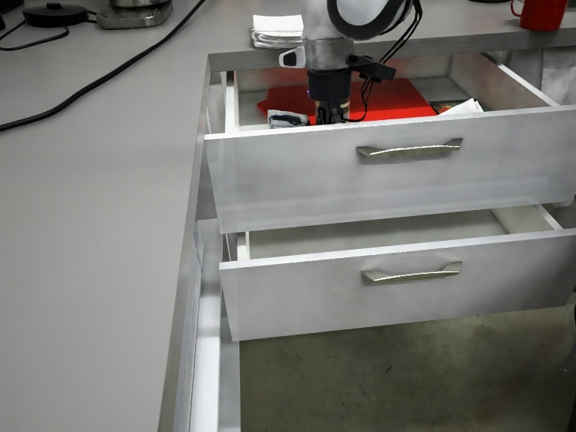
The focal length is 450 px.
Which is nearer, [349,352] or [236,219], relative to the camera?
[236,219]

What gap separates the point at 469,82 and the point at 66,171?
96.5 cm

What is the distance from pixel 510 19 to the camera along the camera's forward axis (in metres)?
1.01

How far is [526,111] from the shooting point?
73.7cm

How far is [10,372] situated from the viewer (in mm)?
334

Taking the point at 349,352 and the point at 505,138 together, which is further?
the point at 349,352

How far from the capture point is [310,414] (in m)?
1.26

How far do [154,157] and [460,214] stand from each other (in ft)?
2.51

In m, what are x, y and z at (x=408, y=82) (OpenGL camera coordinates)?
(0.317, 0.351, -1.187)

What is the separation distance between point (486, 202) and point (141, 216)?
0.64 metres

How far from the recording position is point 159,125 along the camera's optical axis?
2.147 feet

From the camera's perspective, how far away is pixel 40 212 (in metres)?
0.49

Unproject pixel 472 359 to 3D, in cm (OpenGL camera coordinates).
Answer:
(56.5, -44.1, -138.1)

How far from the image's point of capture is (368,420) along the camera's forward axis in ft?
4.08

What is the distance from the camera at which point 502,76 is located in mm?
977

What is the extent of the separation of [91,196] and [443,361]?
1.21 meters

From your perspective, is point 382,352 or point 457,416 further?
point 382,352
